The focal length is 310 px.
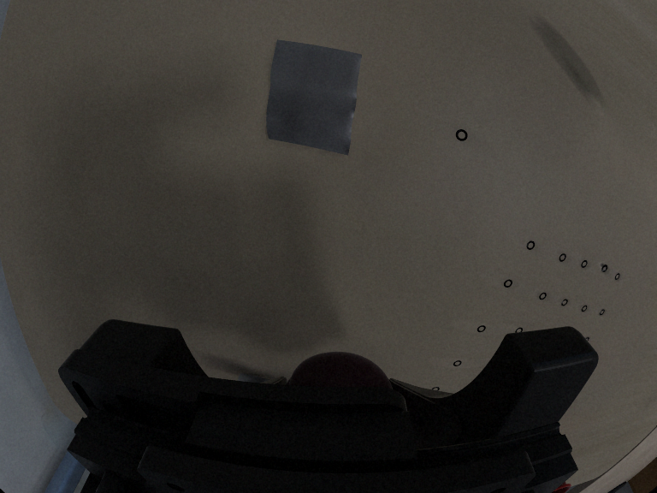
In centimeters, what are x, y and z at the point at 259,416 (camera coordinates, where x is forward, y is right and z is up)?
(3.6, -0.9, -2.2)

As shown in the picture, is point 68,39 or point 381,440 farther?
point 68,39

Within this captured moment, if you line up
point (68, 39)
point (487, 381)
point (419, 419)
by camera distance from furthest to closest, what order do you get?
point (68, 39) > point (419, 419) > point (487, 381)

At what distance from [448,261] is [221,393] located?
0.157 m

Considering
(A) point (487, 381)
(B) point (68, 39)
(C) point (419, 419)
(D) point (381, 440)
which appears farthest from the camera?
(B) point (68, 39)

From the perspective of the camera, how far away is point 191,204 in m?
0.159

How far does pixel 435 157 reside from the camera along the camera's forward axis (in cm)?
14.5

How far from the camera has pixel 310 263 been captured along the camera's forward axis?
0.172 m

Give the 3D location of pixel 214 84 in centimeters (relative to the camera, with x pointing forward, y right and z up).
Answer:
(13.3, -5.8, 8.2)

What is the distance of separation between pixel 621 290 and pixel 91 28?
0.436m

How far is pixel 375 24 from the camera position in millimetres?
119

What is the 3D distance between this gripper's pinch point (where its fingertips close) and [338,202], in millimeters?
96

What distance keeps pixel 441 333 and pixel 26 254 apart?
35.1 cm

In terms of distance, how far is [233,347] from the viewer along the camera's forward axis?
20.1cm

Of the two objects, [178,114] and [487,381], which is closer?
[487,381]

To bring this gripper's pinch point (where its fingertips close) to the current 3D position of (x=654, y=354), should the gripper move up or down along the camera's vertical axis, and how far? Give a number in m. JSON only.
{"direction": "down", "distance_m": 0.068}

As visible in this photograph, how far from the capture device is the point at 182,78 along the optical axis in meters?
0.131

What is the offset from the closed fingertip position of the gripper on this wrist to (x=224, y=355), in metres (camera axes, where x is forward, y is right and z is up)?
(0.055, -0.079, -0.006)

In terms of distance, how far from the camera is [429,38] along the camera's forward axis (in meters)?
0.120

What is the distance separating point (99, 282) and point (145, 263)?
0.182ft

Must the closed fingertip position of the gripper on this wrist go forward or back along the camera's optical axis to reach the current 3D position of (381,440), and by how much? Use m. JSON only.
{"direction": "back", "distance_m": 0.118}

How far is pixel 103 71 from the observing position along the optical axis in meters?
0.126

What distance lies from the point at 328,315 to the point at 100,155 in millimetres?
176

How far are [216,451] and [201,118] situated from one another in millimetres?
152

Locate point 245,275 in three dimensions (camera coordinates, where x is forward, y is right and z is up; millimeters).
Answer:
(176, -49, -17)

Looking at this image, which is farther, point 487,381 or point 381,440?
point 487,381

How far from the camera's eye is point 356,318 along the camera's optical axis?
18.7 centimetres
